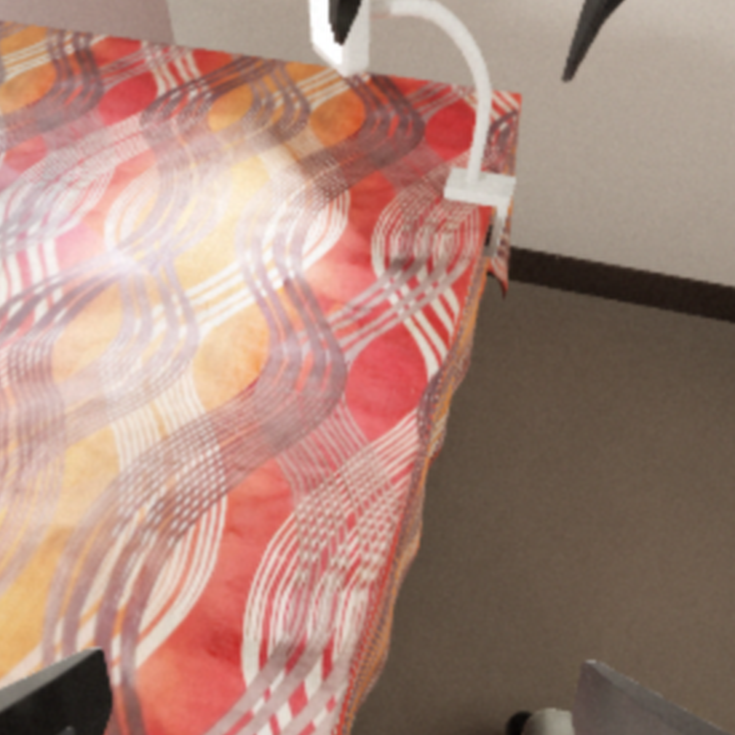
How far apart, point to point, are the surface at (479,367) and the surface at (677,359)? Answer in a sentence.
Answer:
The Euclidean distance from the surface at (479,367) to the surface at (677,359) measures 1.5 feet.
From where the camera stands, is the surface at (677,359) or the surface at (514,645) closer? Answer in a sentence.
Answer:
Of the surface at (677,359) and the surface at (514,645), the lower depth value goes to the surface at (514,645).
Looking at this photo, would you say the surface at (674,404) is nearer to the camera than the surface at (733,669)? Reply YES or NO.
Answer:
NO.
